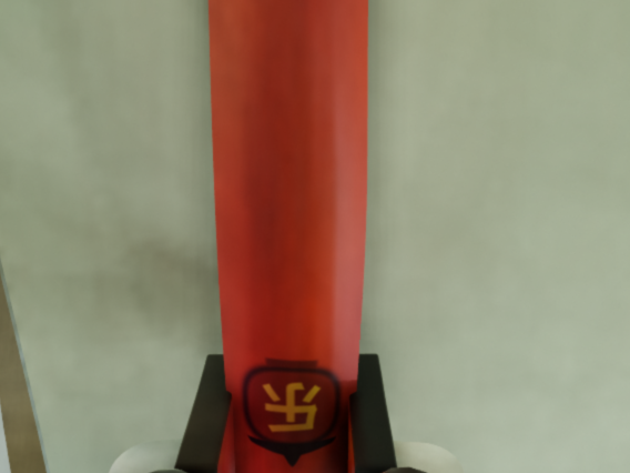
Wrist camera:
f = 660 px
Roughly how much farther back than point (287, 336) is point (149, 336), in meters?
How much farther point (149, 336) is than point (287, 336) from the camera: 0.039m.
Is point (372, 301) nearer to the point the photo was taken from than point (283, 369)?
no
Tell me the distance from the viewpoint to point (102, 92). Answer in meters.
Point (102, 92) lies at roughly 0.138m from the camera.
how about point (382, 21), is it farther than 0.2m from the camera
no
